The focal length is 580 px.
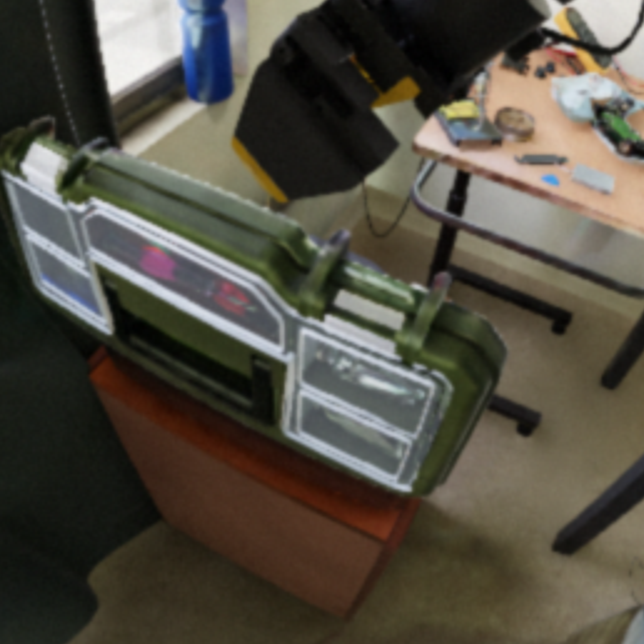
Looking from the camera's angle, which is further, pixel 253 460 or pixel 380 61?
pixel 253 460

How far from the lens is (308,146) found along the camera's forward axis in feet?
0.694

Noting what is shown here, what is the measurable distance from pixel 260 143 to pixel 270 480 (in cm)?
44.4

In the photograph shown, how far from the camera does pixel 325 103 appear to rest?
20.2 cm

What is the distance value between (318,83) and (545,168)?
0.623 metres

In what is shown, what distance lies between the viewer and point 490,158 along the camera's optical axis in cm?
74.0

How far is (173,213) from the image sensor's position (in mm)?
326

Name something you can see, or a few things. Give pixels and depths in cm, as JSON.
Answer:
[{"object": "white controller back shell", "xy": [580, 86], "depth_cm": 87.2}, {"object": "blue water bottle", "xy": [205, 6], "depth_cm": 68.2}, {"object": "green toolbox", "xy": [343, 343], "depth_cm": 31.8}, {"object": "opened controller", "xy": [622, 146], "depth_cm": 73.5}]

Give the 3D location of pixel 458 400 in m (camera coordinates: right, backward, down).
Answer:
(0.073, -0.308, 0.044)

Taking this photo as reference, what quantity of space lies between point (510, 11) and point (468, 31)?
0.063 ft

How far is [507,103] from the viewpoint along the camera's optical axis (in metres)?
0.843

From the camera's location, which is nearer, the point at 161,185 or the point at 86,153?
the point at 161,185

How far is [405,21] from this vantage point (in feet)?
0.681

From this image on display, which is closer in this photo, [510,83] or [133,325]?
[133,325]

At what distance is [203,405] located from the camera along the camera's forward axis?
1.901 ft

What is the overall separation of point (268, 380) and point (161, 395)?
0.928 feet

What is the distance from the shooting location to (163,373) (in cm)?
47.1

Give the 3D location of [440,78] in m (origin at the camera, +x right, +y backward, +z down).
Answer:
(0.049, -0.218, -0.099)
